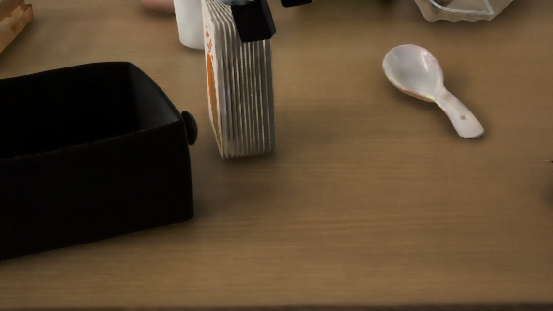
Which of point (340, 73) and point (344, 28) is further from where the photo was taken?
point (344, 28)

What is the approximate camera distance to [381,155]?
35.14 inches

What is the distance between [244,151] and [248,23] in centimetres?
16.7

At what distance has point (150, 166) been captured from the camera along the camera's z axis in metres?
0.79

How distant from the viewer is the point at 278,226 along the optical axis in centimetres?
79.9

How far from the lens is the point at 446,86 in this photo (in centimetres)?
100.9

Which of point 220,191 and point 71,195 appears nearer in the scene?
point 71,195

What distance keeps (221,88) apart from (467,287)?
246 mm

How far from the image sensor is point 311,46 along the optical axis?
1.11 meters

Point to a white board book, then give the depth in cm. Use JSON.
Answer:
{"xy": [247, 99], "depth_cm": 87.7}

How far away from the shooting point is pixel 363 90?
3.313ft

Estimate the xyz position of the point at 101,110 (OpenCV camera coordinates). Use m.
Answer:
(-0.124, -0.032, 0.906)

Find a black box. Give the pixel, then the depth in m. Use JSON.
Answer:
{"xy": [34, 128], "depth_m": 0.895}

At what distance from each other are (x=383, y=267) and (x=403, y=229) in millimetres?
50

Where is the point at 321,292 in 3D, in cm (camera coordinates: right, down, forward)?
(2.5, 7.7, 72.1)

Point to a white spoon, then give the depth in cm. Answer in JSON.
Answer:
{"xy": [402, 71], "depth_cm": 101.6}

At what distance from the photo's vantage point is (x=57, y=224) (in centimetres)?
77.9

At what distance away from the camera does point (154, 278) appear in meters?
0.75

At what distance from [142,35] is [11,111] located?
11.83 inches

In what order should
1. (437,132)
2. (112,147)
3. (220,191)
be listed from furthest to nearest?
(437,132), (220,191), (112,147)
